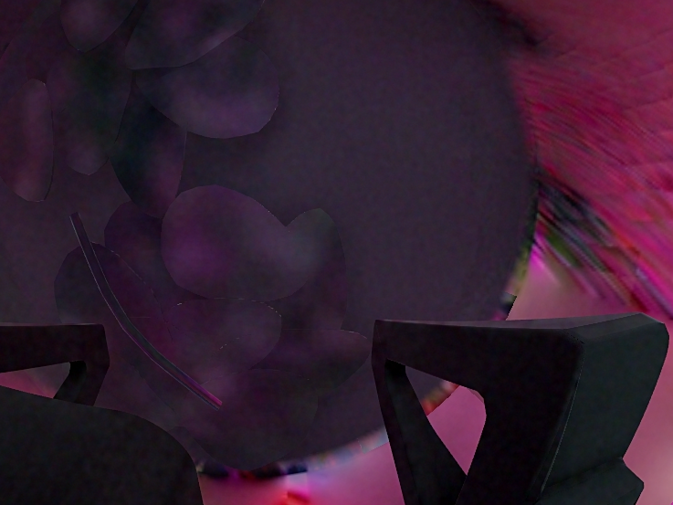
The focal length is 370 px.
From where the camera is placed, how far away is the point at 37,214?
12.3 cm

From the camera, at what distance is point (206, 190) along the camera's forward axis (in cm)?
11.4

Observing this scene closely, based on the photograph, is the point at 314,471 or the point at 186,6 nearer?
the point at 186,6

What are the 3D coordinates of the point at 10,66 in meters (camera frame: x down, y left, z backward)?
(-0.088, 0.151, -0.109)

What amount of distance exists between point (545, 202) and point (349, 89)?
3.67 inches

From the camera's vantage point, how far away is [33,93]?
99mm

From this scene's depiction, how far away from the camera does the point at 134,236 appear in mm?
120

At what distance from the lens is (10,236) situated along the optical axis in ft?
0.400

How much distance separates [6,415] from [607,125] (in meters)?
0.162

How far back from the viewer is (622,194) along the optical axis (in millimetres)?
103

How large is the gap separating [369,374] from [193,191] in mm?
100

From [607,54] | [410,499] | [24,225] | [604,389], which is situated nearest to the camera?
[604,389]

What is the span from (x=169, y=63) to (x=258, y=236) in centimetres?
6.9

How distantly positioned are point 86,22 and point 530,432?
0.541ft

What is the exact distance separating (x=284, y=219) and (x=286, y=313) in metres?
0.036

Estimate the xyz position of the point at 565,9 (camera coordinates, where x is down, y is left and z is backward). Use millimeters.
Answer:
(-86, -89, -99)

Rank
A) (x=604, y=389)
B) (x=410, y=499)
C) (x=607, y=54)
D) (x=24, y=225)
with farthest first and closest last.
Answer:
1. (x=24, y=225)
2. (x=607, y=54)
3. (x=410, y=499)
4. (x=604, y=389)

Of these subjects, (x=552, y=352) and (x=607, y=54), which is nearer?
(x=552, y=352)

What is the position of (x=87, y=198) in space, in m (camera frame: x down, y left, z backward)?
(-0.021, 0.102, -0.127)

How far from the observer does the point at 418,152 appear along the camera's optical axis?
14.3 cm

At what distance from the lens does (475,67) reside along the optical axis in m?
0.143

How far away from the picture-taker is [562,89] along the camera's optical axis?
0.387 feet

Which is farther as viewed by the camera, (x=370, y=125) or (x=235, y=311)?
(x=370, y=125)
